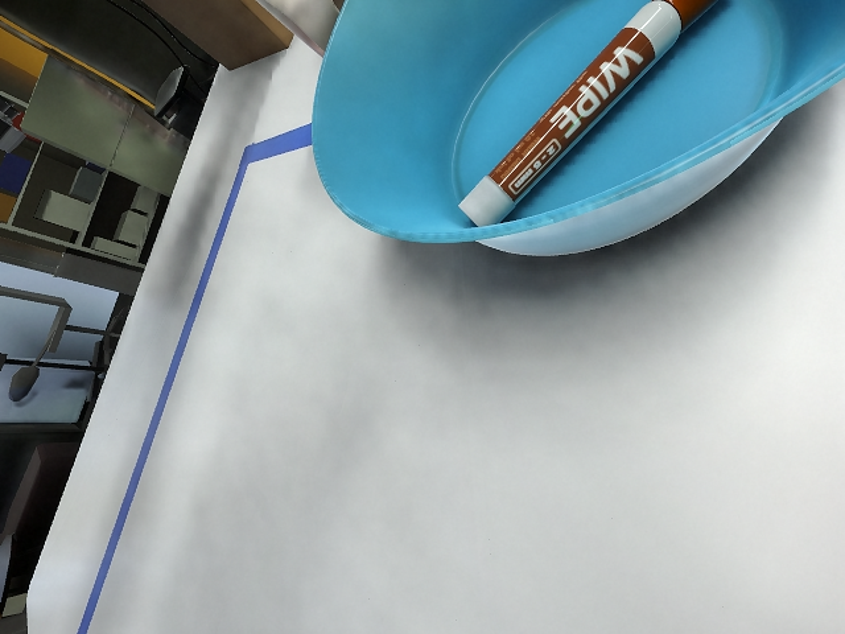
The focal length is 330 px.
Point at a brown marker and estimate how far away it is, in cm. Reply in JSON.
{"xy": [651, 41], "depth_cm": 11.1}
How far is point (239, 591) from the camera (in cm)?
19.4
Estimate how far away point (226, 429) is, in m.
0.25
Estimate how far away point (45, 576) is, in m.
0.42
